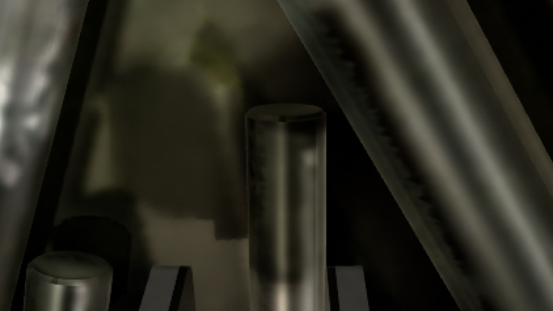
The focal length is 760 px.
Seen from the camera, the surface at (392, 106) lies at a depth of 13.8cm.
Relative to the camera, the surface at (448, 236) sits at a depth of 14.5cm.
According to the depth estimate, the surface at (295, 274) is 15.9cm from the camera.
